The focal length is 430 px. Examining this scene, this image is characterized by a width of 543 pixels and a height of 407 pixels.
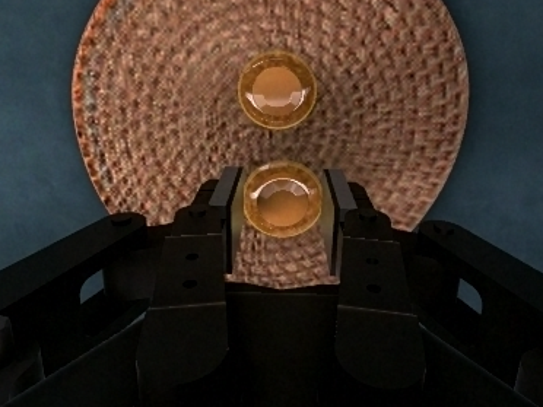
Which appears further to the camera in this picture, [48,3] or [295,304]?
[48,3]

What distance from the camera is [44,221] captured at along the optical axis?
7.75 inches

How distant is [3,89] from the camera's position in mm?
173

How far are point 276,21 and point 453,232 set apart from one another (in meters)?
0.097

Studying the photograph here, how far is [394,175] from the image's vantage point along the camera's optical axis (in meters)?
0.175

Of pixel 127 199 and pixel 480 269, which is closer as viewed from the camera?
pixel 480 269

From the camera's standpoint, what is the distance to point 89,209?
0.194 meters

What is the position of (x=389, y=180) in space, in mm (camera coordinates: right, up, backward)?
(49, 10, -176)

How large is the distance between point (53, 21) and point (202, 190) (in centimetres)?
9.2

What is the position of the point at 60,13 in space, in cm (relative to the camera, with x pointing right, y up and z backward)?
(-8.2, 7.4, -16.0)

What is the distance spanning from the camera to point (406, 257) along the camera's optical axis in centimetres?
10.9

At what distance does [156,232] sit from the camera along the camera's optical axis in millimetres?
116

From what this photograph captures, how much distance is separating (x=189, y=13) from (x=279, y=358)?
0.127 m

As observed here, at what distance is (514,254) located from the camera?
7.78 inches

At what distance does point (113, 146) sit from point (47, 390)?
0.403 ft

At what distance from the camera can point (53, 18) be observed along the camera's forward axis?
0.161 metres

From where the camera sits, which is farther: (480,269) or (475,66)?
(475,66)

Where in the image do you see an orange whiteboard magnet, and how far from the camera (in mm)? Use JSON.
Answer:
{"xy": [267, 191], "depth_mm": 155}
